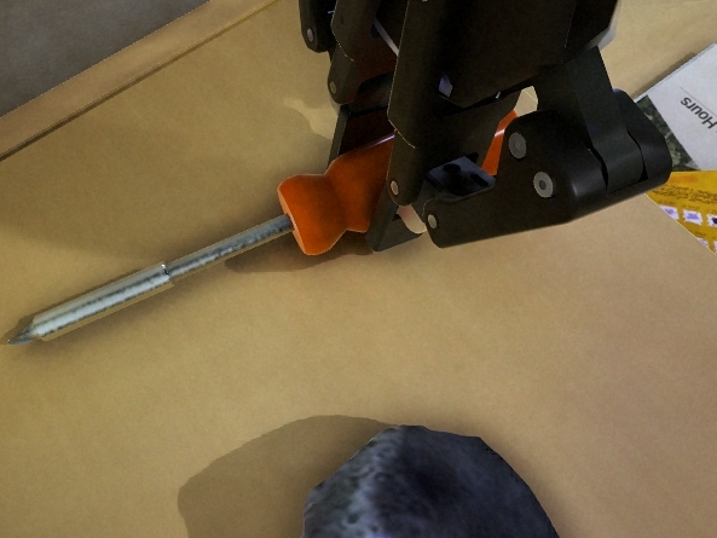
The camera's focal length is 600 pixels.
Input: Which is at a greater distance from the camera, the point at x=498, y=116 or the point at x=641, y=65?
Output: I'd go with the point at x=641, y=65.
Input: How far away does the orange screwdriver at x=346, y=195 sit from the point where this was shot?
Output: It's about 202mm away.
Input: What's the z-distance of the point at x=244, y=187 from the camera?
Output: Depth: 234mm.
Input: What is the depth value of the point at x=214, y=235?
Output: The camera is 225mm from the point at x=214, y=235.
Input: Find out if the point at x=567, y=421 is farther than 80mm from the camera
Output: Yes.
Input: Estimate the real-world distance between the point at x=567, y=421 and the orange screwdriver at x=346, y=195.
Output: 102mm or so.
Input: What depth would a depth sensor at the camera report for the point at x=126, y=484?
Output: Roughly 188mm.
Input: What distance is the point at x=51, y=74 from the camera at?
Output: Maybe 355mm.
